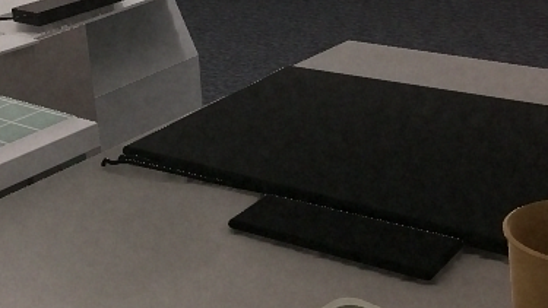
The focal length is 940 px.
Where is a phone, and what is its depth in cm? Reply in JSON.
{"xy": [420, 253], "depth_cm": 66.5}
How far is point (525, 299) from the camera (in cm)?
51.1
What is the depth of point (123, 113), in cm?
169.7
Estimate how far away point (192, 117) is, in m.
0.943
